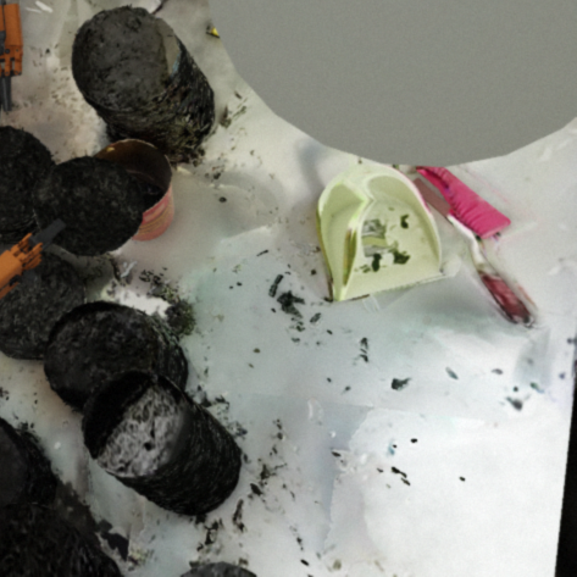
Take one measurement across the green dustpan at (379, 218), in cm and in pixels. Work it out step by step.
Real size ≈ 21.7 cm
Opposite edges: (317, 234), (428, 207)
Size in pixels = sqrt((428 - 317)^2 + (234 - 207)^2) = 114 px
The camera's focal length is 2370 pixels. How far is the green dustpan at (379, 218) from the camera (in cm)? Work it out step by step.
Depth = focal length * real size / size in pixels = 2370 * 21.7 / 114 = 451.1 cm
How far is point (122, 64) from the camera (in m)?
4.41
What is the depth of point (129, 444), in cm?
412.6
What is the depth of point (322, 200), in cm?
453.1
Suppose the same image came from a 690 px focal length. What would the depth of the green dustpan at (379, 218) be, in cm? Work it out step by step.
Depth = focal length * real size / size in pixels = 690 * 21.7 / 114 = 131.3 cm
